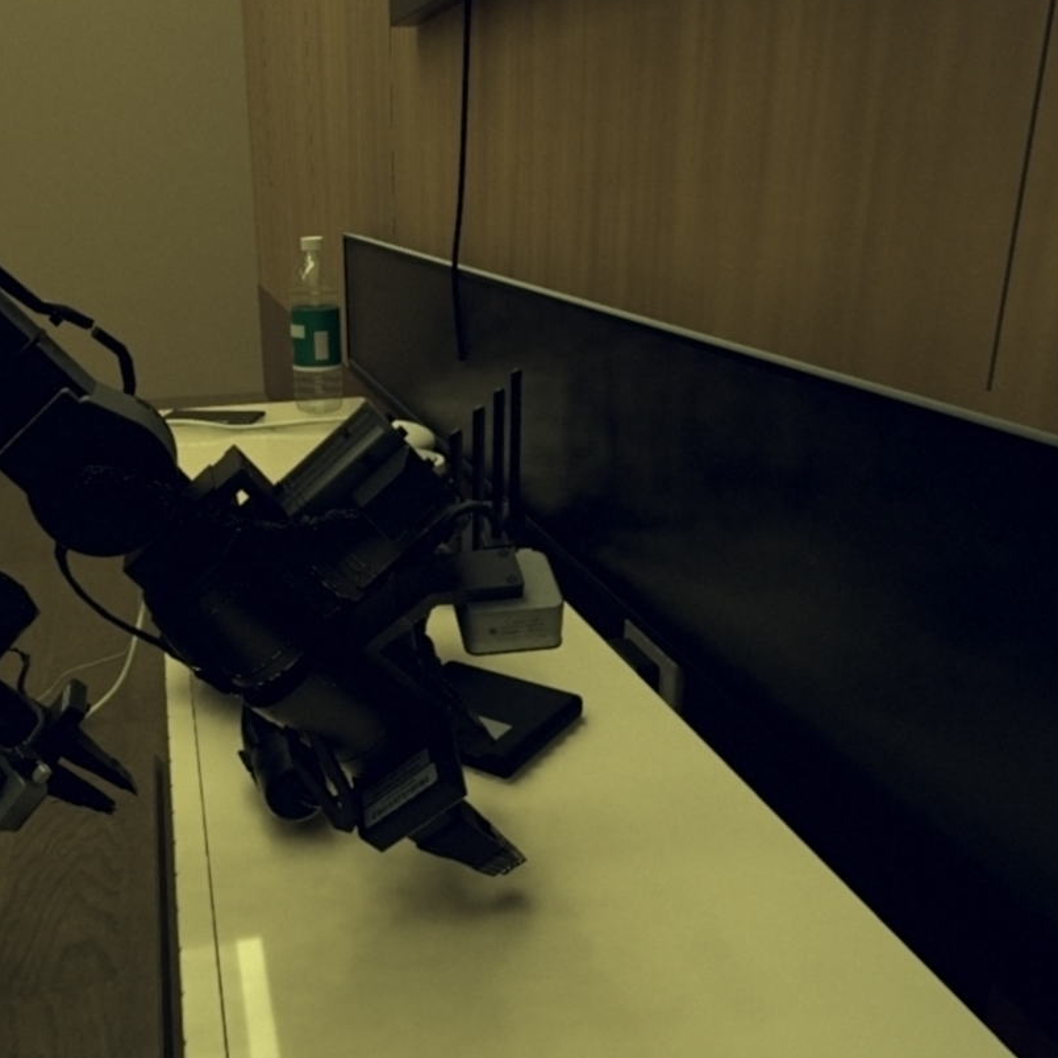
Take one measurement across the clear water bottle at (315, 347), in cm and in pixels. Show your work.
Physical size: about 21.9 cm
Endpoints: (312, 250), (318, 413)
Apparent size = sqrt((318 - 312)^2 + (413 - 250)^2) = 163 px
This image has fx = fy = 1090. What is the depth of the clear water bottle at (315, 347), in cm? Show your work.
Depth = focal length * physical size / apparent size = 1090 * 21.9 / 163 = 146.4 cm
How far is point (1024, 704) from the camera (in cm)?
45.1
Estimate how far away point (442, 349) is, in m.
1.32
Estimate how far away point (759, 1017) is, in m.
0.44
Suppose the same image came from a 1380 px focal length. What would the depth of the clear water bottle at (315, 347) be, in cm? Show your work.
Depth = focal length * physical size / apparent size = 1380 * 21.9 / 163 = 185.4 cm
